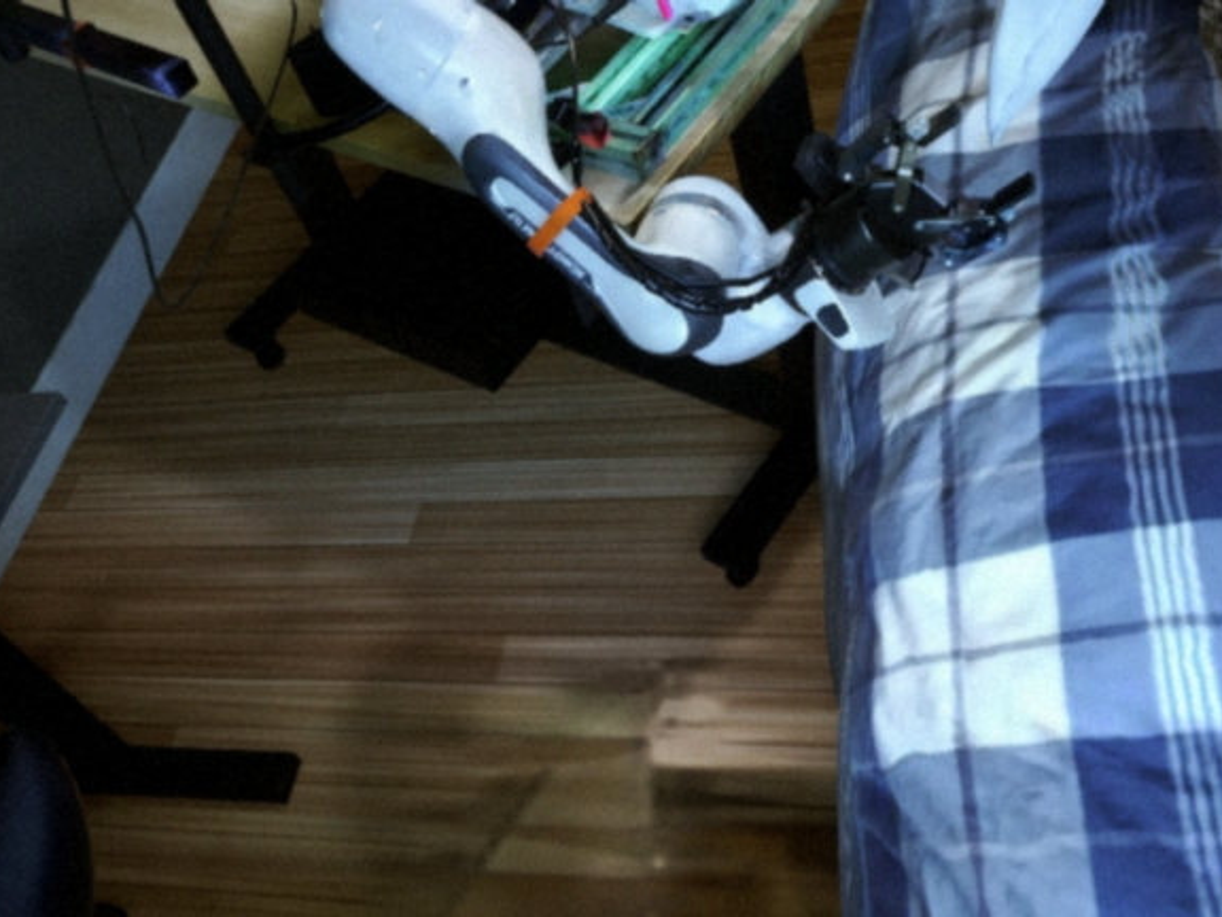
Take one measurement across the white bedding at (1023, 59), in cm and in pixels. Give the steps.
Physical span ≈ 5.9 cm
Opposite edges: (991, 35), (1050, 78)
Apparent span = √((1050 - 991)² + (78 - 35)²) = 73 px
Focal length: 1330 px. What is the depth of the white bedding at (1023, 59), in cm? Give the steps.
Depth = focal length × physical span / apparent span = 1330 × 5.9 / 73 = 107.5 cm
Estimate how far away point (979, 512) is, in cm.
104.6
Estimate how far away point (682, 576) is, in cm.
194.3
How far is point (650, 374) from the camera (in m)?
2.054
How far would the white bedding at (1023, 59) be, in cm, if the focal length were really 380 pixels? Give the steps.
Depth = focal length × physical span / apparent span = 380 × 5.9 / 73 = 30.7 cm
